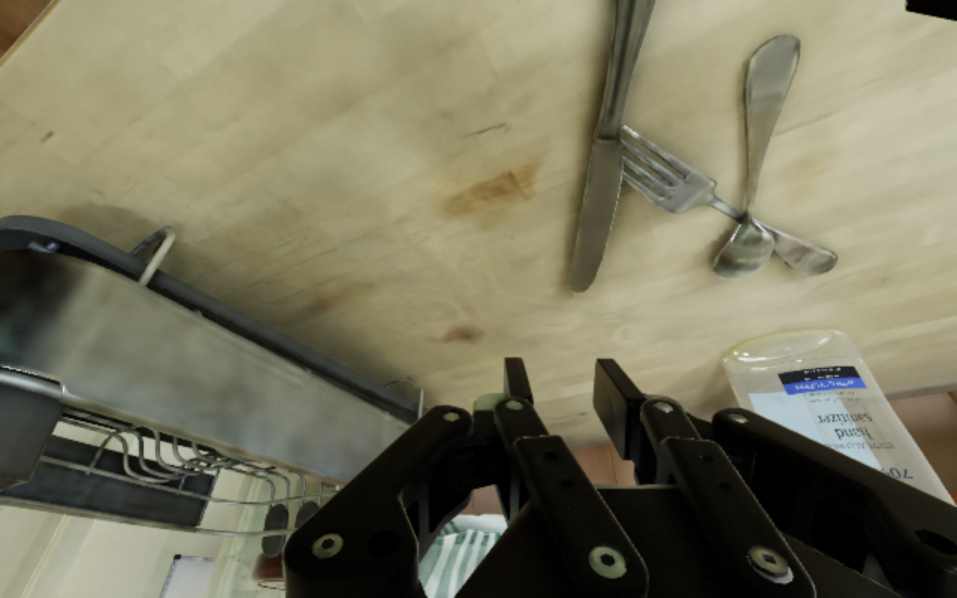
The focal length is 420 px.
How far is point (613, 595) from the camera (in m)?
0.061
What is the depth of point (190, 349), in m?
0.235
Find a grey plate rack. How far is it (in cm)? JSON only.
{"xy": [81, 320], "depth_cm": 19.7}
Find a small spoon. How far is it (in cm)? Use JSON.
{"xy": [778, 66], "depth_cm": 18.7}
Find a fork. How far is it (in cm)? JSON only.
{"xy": [690, 198], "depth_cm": 23.0}
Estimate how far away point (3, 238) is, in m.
0.219
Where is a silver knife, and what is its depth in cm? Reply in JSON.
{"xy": [631, 14], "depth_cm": 16.5}
